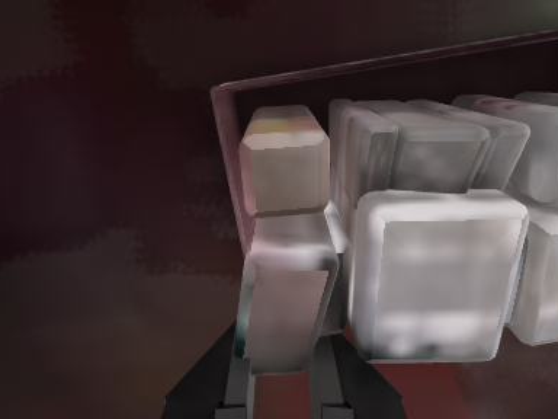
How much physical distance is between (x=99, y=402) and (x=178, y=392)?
0.164 meters

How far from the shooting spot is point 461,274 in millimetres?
107

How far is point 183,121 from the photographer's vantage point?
0.579ft

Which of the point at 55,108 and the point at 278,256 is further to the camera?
the point at 55,108

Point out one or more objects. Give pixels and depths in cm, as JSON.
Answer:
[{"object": "small rectangular block", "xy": [289, 294], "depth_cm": 10.9}]

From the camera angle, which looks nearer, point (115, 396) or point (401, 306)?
point (401, 306)

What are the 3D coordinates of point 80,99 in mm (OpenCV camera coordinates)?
(-89, -49, 173)

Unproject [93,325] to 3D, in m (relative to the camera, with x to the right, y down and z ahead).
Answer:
(-0.103, 0.064, 0.216)

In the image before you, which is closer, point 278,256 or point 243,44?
point 278,256

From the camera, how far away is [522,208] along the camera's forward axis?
10.2cm

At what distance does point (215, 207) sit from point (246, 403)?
104 mm

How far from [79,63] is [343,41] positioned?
0.114m

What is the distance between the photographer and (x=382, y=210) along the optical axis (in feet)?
0.333

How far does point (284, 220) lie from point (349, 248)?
2.3cm

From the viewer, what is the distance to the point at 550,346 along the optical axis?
0.222m

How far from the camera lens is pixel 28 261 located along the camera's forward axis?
0.201 m

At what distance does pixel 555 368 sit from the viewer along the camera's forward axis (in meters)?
0.228

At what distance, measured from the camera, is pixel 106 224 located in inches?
7.65
